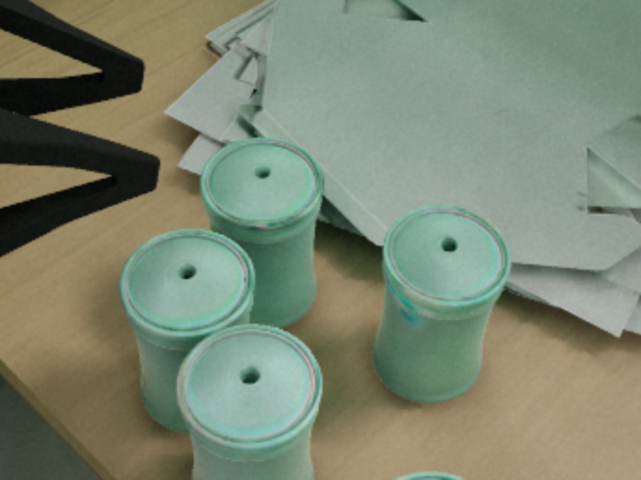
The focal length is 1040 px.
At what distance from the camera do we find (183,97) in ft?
1.845

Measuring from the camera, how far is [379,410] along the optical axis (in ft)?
1.510

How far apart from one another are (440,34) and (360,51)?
1.94 inches

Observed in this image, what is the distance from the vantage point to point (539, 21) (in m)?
0.602

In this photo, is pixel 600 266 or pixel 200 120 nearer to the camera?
pixel 600 266

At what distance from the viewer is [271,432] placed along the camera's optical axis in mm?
366

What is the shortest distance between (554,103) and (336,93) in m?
0.118

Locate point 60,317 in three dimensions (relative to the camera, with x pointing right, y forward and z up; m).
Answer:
(-0.120, 0.487, -0.036)

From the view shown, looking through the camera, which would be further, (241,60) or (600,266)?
(241,60)

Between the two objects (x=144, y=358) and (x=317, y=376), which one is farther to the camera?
(x=144, y=358)

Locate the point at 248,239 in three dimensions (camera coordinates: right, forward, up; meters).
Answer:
(-0.030, 0.432, 0.000)

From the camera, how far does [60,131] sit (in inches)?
13.72

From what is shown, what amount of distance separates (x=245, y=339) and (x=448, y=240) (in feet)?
0.301

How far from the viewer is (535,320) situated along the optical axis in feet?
1.619

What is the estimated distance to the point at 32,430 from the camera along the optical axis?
790 millimetres

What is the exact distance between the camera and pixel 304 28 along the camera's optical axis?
0.590 m

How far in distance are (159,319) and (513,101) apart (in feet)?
0.831
